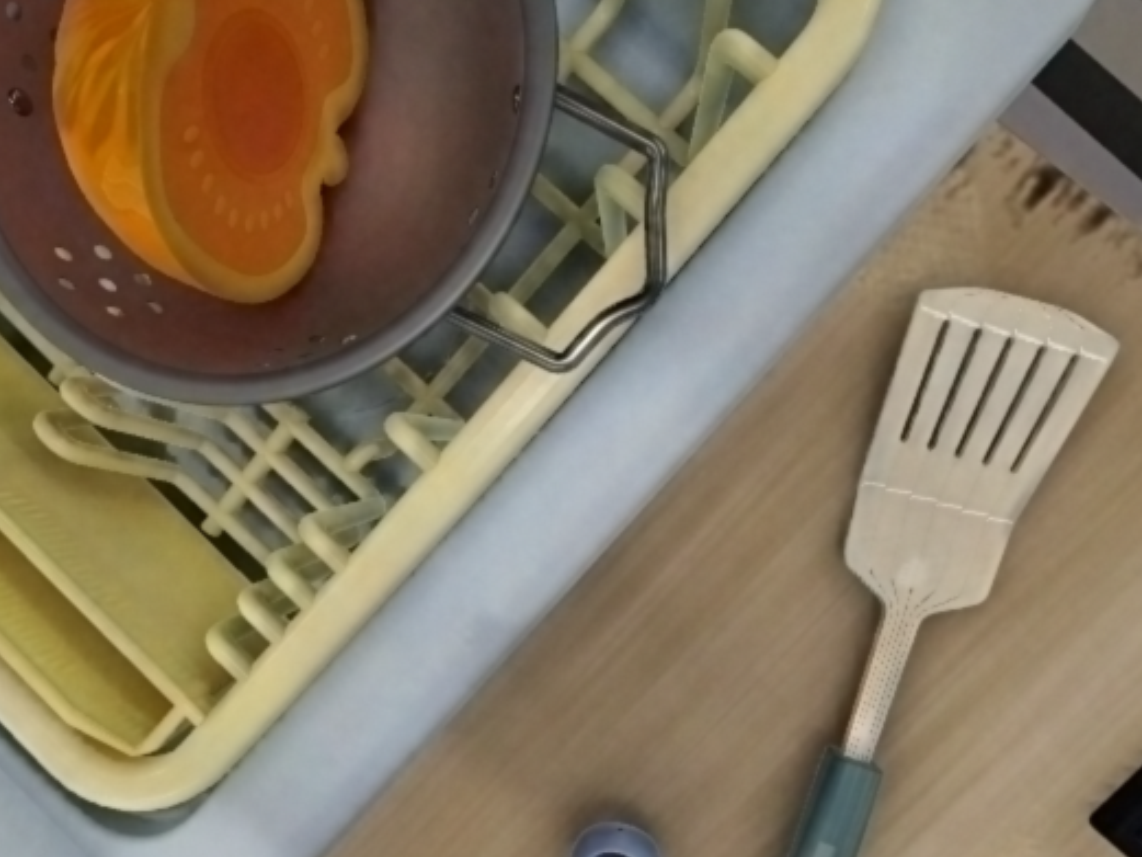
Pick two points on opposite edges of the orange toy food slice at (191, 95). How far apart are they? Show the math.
True span ≈ 5.0 cm
Opposite edges: (52, 95), (358, 95)
Apparent span = 358 - 52 = 306 px
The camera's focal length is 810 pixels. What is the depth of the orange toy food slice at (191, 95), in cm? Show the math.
Depth = focal length × true span / apparent span = 810 × 5.0 / 306 = 13.2 cm
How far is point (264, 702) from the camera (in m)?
0.13
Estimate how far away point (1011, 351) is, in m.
0.18
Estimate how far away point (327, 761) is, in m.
0.14
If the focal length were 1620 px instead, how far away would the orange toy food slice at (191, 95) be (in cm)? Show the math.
Depth = focal length × true span / apparent span = 1620 × 5.0 / 306 = 26.5 cm
